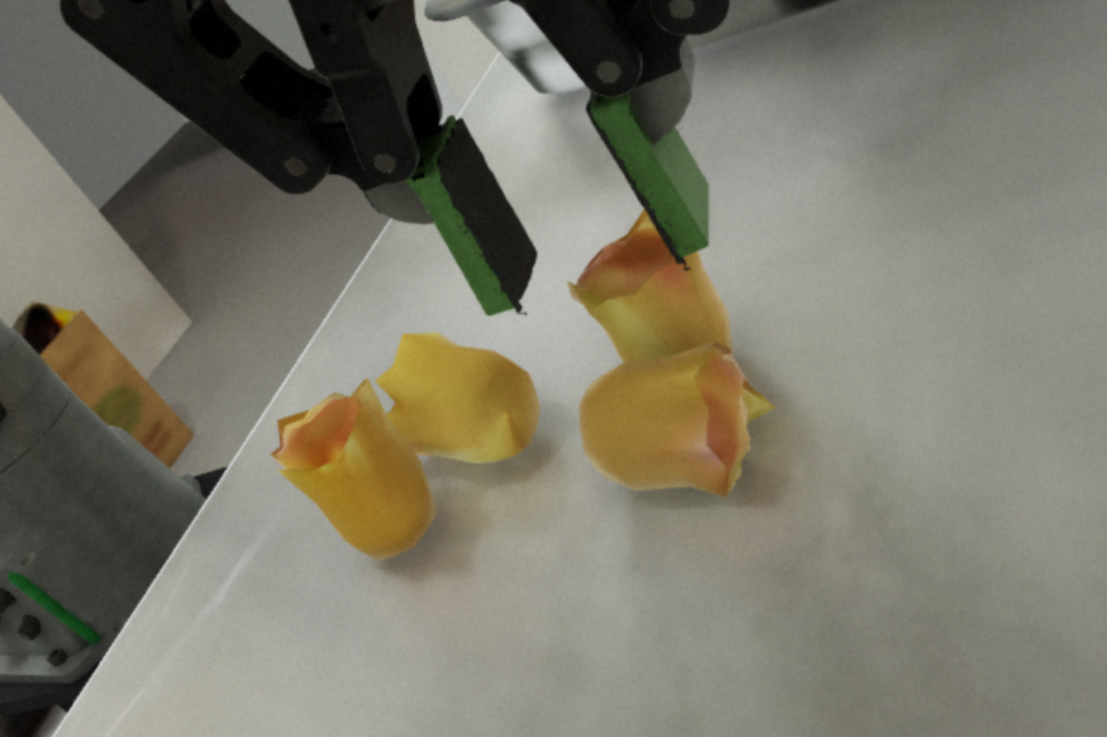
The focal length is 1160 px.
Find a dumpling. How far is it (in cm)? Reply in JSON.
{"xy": [676, 435], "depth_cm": 23.3}
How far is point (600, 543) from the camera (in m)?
0.248
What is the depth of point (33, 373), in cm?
75.2
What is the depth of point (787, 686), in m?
0.196
